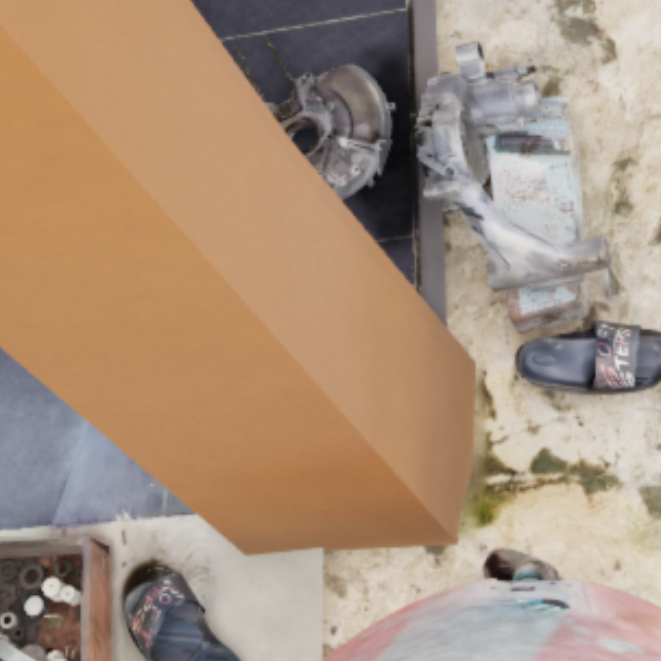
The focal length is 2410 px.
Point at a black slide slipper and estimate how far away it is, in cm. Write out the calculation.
Location: (644, 365)
Endpoints: (596, 318), (596, 394)
Span in the image = 394 - 318 = 76 px
Real span: about 12.2 cm
Distance = focal length * real span / span in the image = 2410 * 12.2 / 76 = 386.9 cm
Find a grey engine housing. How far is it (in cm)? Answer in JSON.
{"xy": [352, 158], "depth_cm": 392.4}
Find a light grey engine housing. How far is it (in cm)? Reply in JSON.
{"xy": [463, 99], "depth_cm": 396.6}
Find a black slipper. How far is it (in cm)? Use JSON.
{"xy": [195, 651], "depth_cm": 368.5}
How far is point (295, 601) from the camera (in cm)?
369.5
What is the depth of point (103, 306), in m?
2.83
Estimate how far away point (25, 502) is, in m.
3.85
